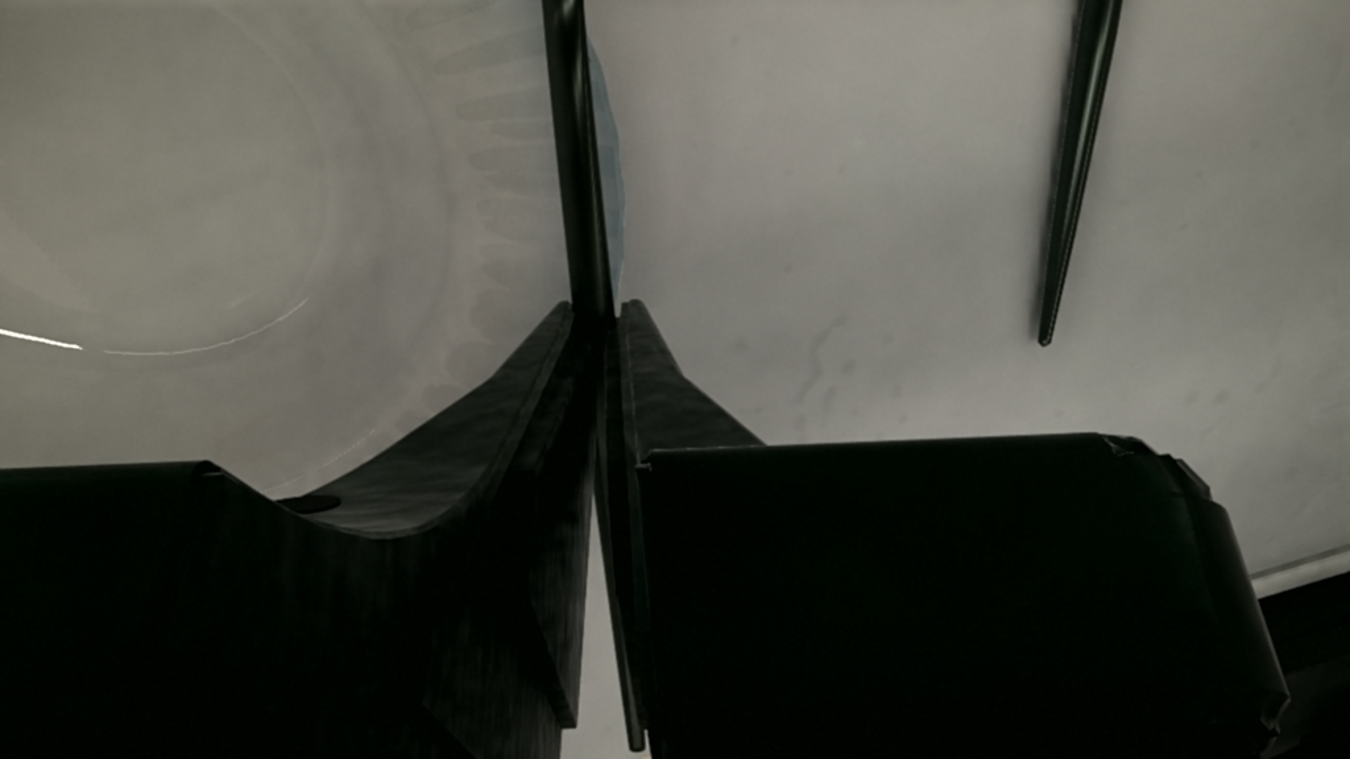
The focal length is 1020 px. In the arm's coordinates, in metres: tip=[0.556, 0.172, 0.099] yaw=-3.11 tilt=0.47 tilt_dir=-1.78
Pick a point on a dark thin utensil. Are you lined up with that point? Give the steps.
Dark thin utensil: pixel (1094, 17)
Spot straight below the gripper: (573, 181)
Offset right in the picture ≈ 0.107 m
Offset up in the picture ≈ 0.014 m
Picture right, in the arm's axes = (cos(yaw), sin(yaw)) = (cos(-3.11), sin(-3.11)) = (-1.000, -0.032)
Picture up, in the arm's axes = (-sin(yaw), cos(yaw)) = (0.032, -1.000)
Move = offset right × picture right + offset up × picture up = 0.107 × (-1.000, -0.032) + 0.014 × (0.032, -1.000) = (-0.107, -0.017) m
Target = tip + move = (0.556, 0.172) + (-0.107, -0.017) = (0.449, 0.155) m
Length of the move = √((-0.107)² + (-0.017)²) = 0.108 m
Lined up (within 0.02 m)? 0.108 ≥ 0.02, so no
